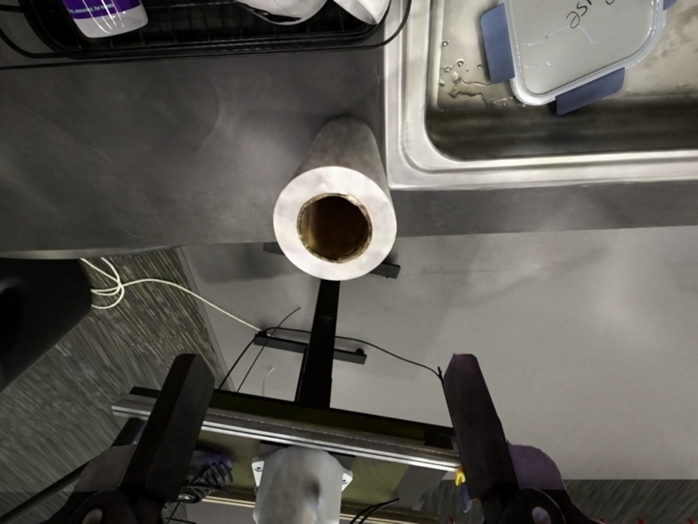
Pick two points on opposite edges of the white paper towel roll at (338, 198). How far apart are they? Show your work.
Real size: about 6.2 cm
Edge pixels: (273, 216), (388, 186)
Size in pixels = sqrt((388 - 273)^2 + (216 - 186)^2) = 119 px
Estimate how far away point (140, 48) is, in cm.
23.1
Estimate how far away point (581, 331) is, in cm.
159.6
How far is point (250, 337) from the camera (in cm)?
168.1
